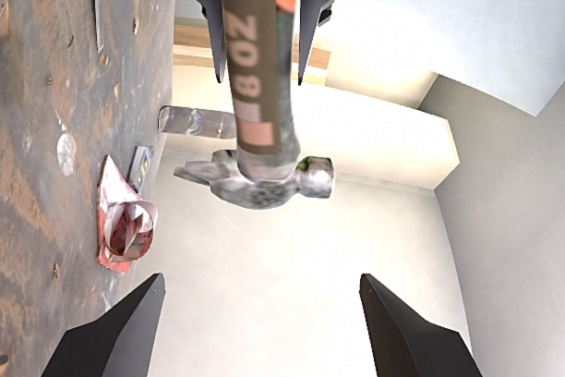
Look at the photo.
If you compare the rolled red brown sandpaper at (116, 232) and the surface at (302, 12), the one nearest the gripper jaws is the surface at (302, 12).
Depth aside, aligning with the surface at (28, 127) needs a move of 17.5 centimetres to the left and 3.5 centimetres up.
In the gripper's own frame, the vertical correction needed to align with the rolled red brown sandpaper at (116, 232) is 14.5 centimetres down.
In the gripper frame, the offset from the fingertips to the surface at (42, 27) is 16.4 centimetres to the left, 10.9 centimetres up and 15.5 centimetres forward.
